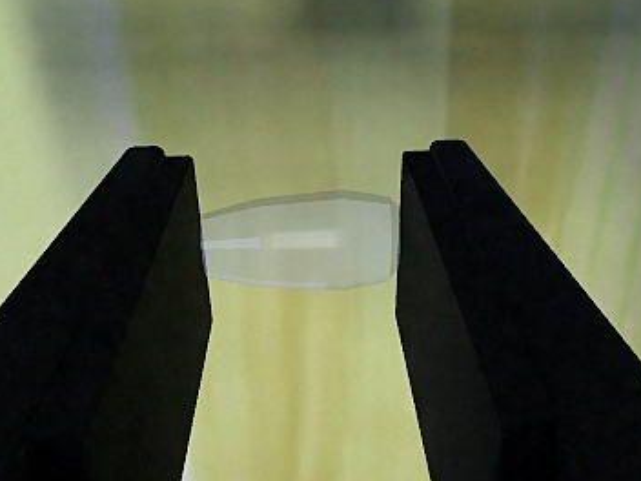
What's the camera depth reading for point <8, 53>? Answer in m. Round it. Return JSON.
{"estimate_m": 0.16}
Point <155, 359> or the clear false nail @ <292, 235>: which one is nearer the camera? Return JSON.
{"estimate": "point <155, 359>"}
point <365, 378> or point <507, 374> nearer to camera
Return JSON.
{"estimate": "point <507, 374>"}
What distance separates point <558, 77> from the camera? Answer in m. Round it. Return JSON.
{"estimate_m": 0.16}
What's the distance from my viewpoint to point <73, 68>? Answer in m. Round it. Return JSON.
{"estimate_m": 0.16}
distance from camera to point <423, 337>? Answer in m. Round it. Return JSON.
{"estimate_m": 0.06}
